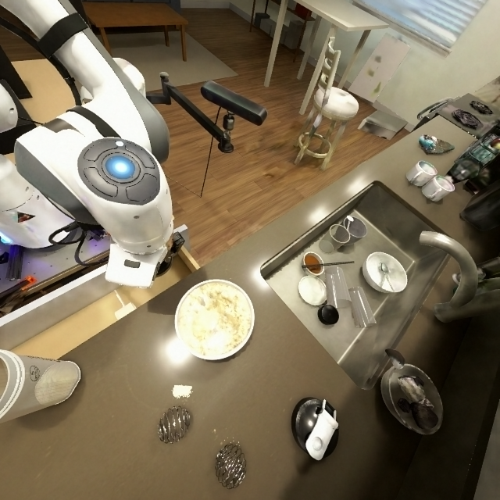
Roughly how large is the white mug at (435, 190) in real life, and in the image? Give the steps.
Real span ≈ 10.9 cm
Edges: (427, 197), (448, 180)
Apparent span = √((448 − 427)² + (197 − 180)²) = 27 px
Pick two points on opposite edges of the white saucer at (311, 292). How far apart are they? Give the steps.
Real span ≈ 10.9 cm
Edges: (312, 276), (312, 304)
Apparent span = 304 − 276 = 28 px
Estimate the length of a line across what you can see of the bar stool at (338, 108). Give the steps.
Real span ≈ 40.5 cm
Edges: (313, 100), (356, 114)
Apparent span = √((356 − 313)² + (114 − 100)²) = 45 px
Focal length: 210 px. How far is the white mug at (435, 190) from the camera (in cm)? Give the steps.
Depth = focal length × real span / apparent span = 210 × 10.9 / 27 = 84.8 cm
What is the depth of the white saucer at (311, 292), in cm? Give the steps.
Depth = focal length × real span / apparent span = 210 × 10.9 / 28 = 81.8 cm
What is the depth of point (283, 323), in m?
0.53
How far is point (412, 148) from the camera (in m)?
1.09
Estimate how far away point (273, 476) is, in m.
0.39
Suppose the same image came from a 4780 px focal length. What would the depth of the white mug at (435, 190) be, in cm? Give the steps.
Depth = focal length × real span / apparent span = 4780 × 10.9 / 27 = 1929.7 cm
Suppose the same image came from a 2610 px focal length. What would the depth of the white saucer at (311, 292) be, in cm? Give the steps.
Depth = focal length × real span / apparent span = 2610 × 10.9 / 28 = 1016.0 cm
